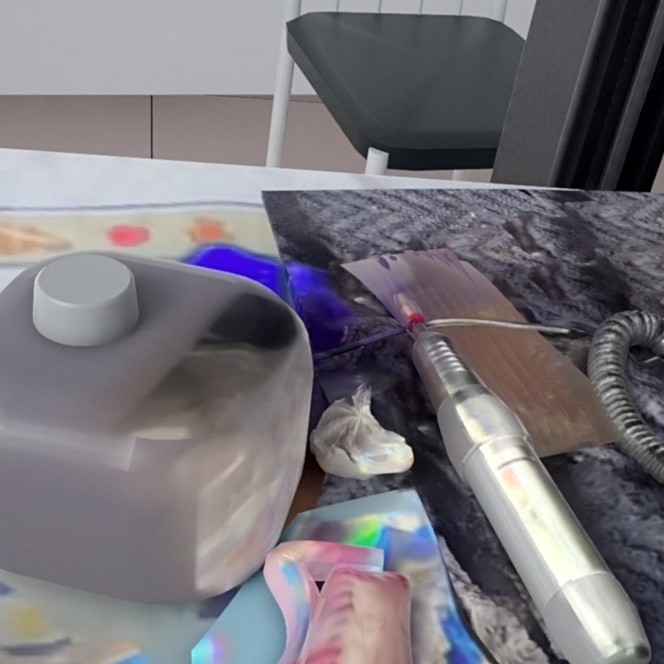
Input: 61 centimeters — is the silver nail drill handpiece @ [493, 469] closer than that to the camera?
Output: Yes
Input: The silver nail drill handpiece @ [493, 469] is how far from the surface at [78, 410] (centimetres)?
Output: 12 centimeters
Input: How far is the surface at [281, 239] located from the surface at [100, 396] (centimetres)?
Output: 18 centimeters
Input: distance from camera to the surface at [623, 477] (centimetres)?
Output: 32 centimeters
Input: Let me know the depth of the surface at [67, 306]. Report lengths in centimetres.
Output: 25 centimeters
